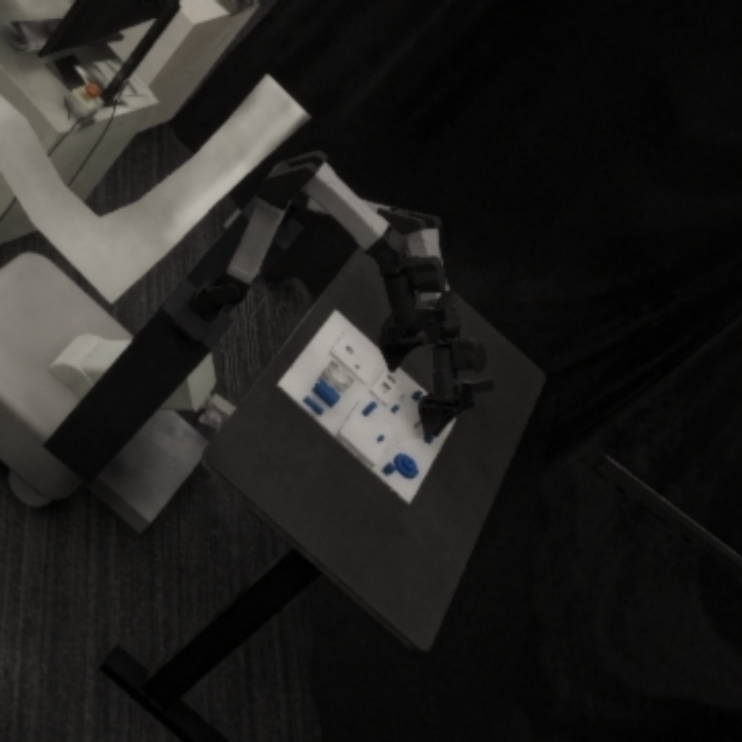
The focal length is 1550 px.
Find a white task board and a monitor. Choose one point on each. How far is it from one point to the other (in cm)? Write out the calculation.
White task board: at (365, 372), depth ~ 351.7 cm
Monitor: at (81, 19), depth ~ 369.7 cm
Offset across the image ~ 107.5 cm
Depth offset = 369.7 - 351.7 = 18.0 cm
Straight-line distance = sqrt(offset across the image**2 + depth offset**2) = sqrt(107.5**2 + 18.0**2) = 109.0 cm
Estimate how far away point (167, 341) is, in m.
3.286
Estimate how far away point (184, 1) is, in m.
4.554
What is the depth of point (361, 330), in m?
3.641
